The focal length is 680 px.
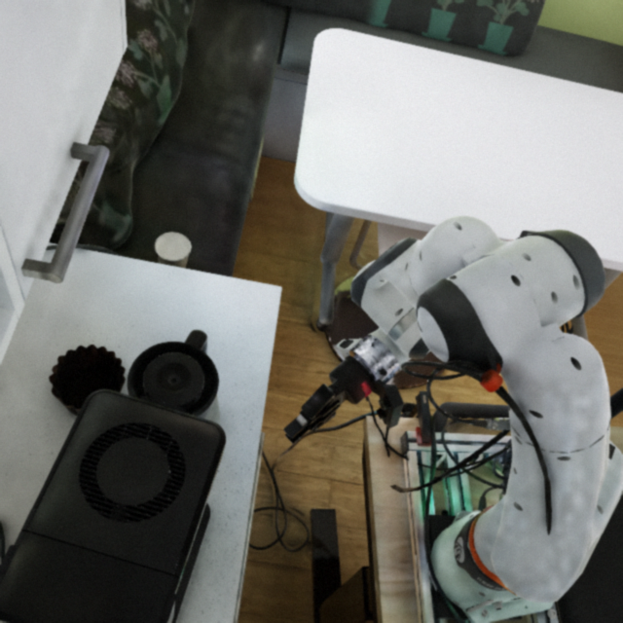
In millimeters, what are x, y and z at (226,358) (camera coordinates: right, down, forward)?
(-155, 86, 1232)

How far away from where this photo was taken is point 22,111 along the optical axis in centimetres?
56.6

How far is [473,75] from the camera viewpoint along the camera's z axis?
2.12 m

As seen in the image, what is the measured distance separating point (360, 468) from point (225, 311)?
3.426 feet

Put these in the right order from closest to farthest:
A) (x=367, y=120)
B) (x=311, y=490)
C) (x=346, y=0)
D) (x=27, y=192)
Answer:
(x=27, y=192) < (x=367, y=120) < (x=311, y=490) < (x=346, y=0)

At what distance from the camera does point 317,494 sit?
2074 millimetres

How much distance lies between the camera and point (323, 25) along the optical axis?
246.6 cm

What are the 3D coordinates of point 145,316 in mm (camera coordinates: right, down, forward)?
(-306, 10, 1247)

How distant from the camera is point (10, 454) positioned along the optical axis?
107.0 centimetres

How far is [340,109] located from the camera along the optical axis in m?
1.92

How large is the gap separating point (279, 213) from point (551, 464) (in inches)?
78.98

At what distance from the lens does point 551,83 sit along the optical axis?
2177mm

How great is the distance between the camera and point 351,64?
2.04 metres

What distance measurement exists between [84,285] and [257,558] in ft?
3.46

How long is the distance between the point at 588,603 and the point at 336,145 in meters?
1.23

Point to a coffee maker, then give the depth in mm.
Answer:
[81,549], 695 mm

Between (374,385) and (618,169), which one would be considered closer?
(374,385)
